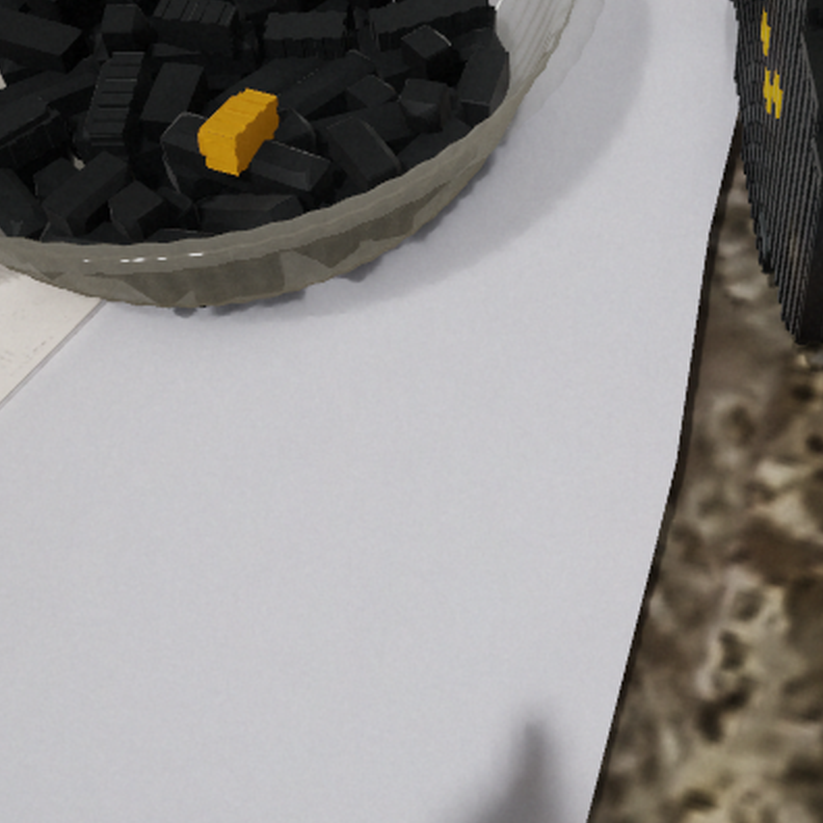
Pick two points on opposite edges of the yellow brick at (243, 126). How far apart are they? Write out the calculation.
Actual span ≈ 1.7 cm
Endpoints: (205, 165), (275, 95)
Span in pixels = √((275 - 205)² + (165 - 95)²) = 99 px
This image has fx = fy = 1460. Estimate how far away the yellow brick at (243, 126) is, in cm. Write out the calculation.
Depth = focal length × actual span / span in pixels = 1460 × 1.7 / 99 = 25.1 cm
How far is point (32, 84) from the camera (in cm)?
26.8
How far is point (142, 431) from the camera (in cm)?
24.5
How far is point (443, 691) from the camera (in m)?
0.21
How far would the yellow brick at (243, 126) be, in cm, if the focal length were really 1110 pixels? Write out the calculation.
Depth = focal length × actual span / span in pixels = 1110 × 1.7 / 99 = 19.1 cm
